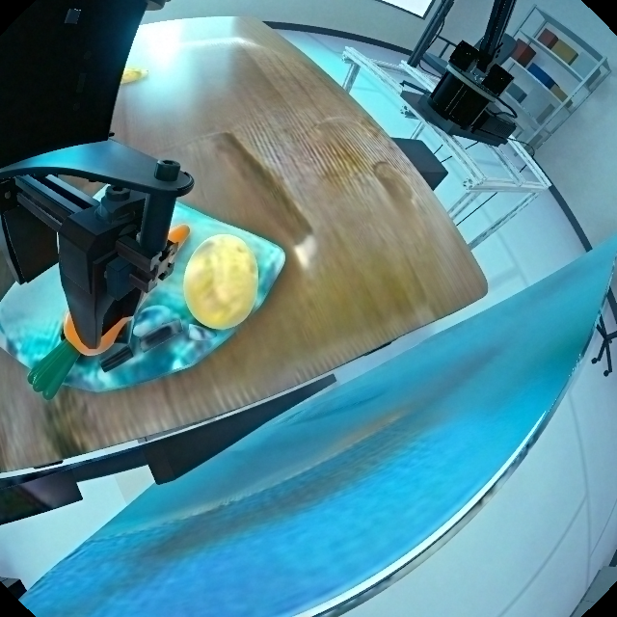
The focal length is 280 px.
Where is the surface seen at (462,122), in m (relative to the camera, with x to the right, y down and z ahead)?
(0.241, -0.291, 0.332)

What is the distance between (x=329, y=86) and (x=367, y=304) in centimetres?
32.8

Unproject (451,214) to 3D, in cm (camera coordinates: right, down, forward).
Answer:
(25.9, -17.0, 44.9)

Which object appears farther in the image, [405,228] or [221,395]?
[405,228]

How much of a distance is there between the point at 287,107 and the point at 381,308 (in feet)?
0.807

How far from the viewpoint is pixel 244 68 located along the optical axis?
0.284 meters

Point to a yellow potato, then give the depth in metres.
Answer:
(228, 291), 0.124 metres

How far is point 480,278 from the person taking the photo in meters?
0.238

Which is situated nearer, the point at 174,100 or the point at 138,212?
the point at 138,212

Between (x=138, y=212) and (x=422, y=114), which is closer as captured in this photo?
(x=138, y=212)

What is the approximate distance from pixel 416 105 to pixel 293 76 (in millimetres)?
220

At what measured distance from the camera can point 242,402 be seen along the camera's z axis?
149mm

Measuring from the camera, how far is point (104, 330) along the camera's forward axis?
0.273ft

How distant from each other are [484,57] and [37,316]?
56.4 cm

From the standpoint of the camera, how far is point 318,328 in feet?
0.580

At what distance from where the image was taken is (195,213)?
0.164 m

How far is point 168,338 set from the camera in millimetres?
126

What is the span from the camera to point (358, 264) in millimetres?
202
